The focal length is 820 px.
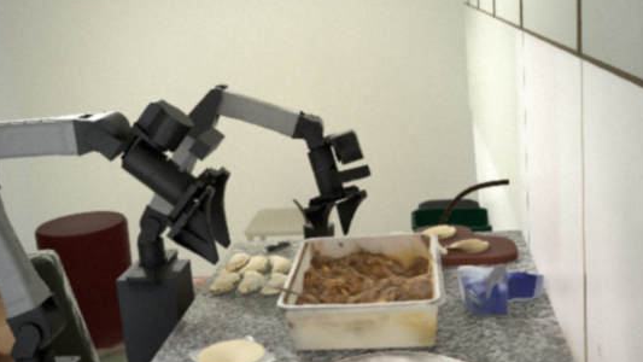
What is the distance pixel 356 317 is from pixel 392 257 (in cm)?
37.6

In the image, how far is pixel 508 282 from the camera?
1.574 metres

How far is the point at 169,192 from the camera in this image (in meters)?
1.225

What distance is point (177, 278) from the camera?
190.7 cm

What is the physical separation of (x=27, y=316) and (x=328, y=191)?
0.757 m

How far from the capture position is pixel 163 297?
1.889m

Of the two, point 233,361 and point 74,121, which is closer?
point 74,121

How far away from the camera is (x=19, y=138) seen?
1235 mm

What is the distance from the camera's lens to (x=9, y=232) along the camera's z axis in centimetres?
129.8

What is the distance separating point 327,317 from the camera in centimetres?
140.8

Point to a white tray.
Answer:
(413, 327)

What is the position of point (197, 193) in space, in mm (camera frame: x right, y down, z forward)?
(-192, 20, 1254)

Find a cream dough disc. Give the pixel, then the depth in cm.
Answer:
[241, 349], 144.4 cm

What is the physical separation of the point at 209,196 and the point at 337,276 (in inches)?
21.65

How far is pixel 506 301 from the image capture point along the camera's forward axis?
1525mm

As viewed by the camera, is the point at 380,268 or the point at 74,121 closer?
the point at 74,121

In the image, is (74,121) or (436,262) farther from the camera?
(436,262)

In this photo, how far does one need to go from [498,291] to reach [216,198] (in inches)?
22.52

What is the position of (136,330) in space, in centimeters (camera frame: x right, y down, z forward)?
(-43.6, 35.2, 191.7)

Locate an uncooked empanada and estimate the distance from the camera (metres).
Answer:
(217, 286), 1.757 metres
